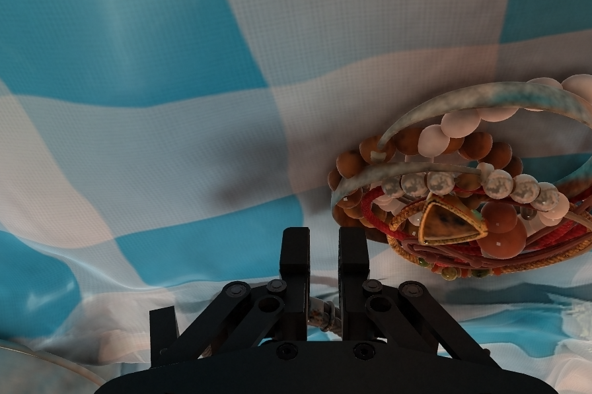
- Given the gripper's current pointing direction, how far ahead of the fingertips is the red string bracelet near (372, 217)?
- 1.0 cm
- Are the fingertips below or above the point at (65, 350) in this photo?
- above
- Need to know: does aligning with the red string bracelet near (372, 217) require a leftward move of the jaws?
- no
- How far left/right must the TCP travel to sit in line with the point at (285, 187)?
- left 1.2 cm
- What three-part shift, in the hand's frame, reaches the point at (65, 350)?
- left 11.0 cm; down 7.1 cm; forward 2.5 cm
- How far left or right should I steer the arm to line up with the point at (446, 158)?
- right 3.8 cm
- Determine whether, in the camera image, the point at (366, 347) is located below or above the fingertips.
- below
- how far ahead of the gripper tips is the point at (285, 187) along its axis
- 1.1 cm
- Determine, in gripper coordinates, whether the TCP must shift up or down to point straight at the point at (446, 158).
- up
